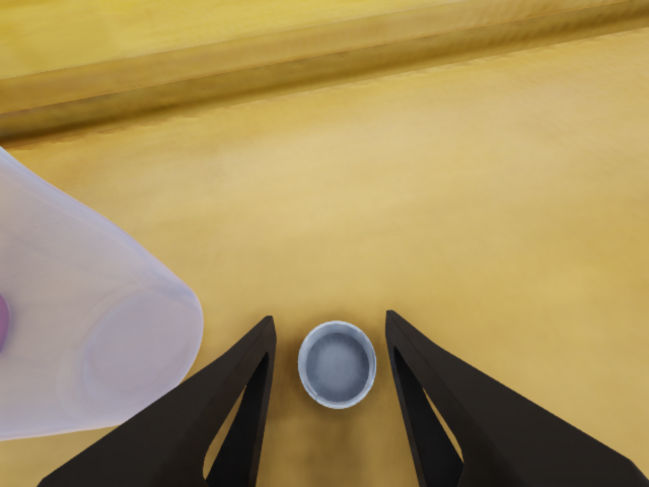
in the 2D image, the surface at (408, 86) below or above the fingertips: above
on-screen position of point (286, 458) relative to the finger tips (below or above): below
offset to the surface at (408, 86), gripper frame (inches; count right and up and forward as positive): (3, 4, 8)
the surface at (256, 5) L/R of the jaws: left
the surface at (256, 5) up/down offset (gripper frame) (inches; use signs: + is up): 7
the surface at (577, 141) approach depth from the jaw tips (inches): 5
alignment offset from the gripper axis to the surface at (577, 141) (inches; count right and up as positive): (7, 3)
